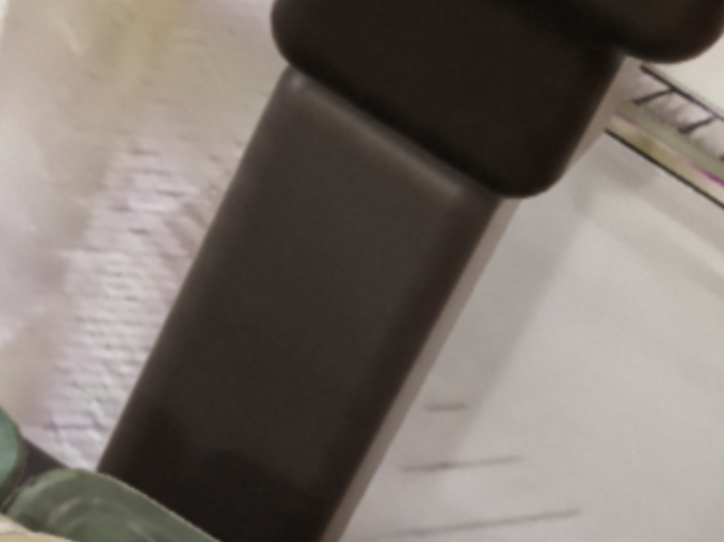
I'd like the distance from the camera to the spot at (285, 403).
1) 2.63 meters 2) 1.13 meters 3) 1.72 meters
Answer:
1
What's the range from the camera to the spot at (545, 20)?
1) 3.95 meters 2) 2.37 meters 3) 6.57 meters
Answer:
2
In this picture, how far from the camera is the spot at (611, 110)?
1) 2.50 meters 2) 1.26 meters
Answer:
1
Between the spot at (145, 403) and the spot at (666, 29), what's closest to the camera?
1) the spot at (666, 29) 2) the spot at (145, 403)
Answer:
1
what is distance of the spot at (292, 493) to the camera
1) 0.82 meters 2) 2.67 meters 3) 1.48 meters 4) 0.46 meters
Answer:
2
